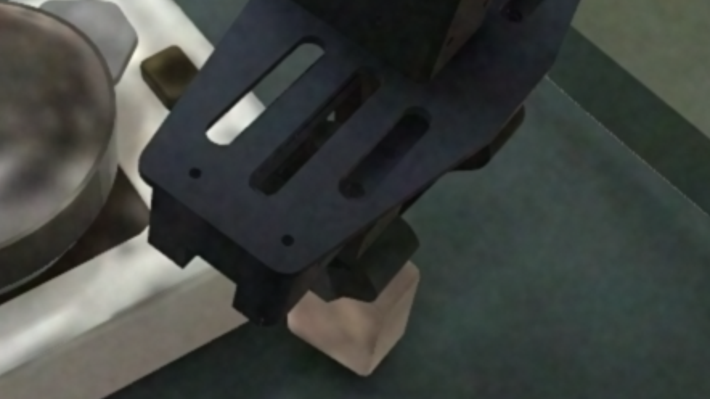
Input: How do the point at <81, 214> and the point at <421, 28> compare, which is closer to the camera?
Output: the point at <421, 28>
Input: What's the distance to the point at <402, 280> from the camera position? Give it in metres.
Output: ~0.338m
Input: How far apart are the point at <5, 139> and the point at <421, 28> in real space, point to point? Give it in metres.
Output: ~0.143m
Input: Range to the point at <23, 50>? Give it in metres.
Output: ~0.341m
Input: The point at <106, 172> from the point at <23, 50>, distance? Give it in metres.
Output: ~0.048m
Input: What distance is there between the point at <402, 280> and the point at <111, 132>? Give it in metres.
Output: ~0.101m
